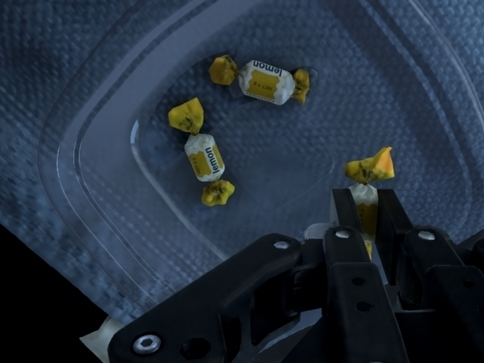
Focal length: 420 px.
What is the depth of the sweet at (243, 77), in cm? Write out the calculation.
True size ≈ 4.8 cm
Edges: (209, 71), (308, 90)
Apparent size = sqrt((308 - 209)^2 + (90 - 71)^2) = 101 px
Depth = focal length * true size / apparent size = 420 * 4.8 / 101 = 20.0 cm
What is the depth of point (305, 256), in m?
0.124
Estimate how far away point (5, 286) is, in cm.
27.5
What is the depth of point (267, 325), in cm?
12.2
